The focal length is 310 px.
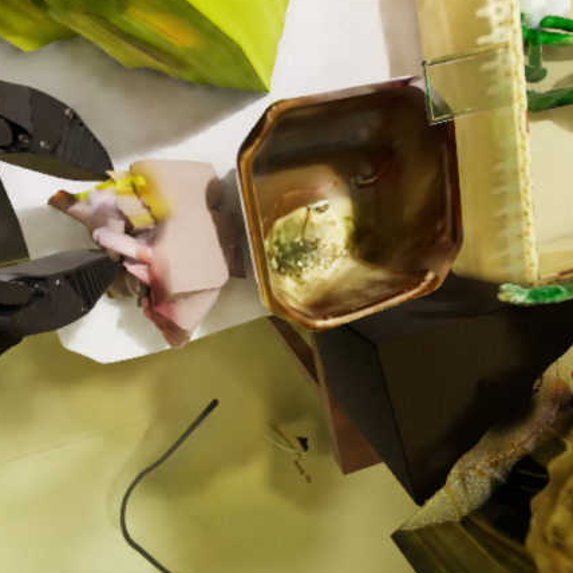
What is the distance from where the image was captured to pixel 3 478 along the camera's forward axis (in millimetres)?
737

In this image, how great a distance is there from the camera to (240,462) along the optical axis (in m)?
0.928

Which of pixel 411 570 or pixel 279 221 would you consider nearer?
pixel 279 221

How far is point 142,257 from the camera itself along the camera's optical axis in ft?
0.493

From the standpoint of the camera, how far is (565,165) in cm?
28.3

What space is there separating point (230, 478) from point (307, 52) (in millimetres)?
1036

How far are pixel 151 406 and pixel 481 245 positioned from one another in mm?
838

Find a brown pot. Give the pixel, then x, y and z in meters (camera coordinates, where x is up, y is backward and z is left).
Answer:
(319, 248), at (0.029, -0.232, -0.021)

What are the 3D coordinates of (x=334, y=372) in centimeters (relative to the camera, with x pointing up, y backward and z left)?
(-8.8, -34.2, -4.4)

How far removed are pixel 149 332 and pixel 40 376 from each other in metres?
0.740

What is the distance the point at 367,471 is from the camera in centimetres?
106.6

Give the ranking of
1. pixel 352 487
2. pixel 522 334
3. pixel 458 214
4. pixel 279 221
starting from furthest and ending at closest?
pixel 352 487
pixel 522 334
pixel 279 221
pixel 458 214

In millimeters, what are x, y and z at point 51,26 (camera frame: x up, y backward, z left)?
(150, -151, 135)

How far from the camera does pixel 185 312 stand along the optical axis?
0.168 meters

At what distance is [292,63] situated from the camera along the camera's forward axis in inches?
8.13

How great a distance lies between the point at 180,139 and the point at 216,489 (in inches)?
39.85

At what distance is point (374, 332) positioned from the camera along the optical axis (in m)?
0.233

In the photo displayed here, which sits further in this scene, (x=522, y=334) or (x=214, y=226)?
(x=522, y=334)
